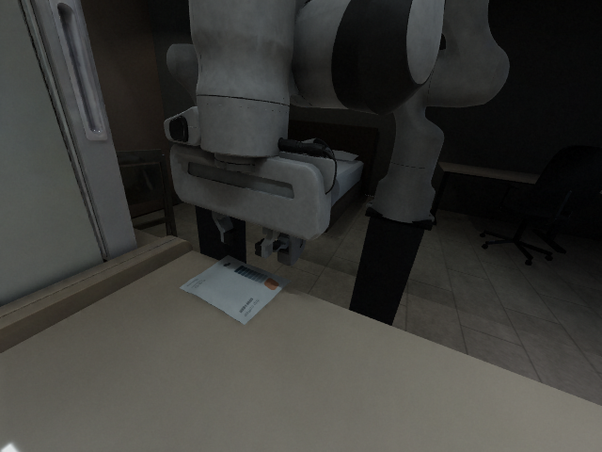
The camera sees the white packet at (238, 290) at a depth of 30.8 cm.
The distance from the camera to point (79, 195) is 27.2 cm.
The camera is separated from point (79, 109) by 25.4 cm.
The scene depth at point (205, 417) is 18.2 cm.
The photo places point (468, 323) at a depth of 148.8 cm.
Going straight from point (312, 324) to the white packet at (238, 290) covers 10.8 cm.
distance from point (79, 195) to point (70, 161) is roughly 3.9 cm
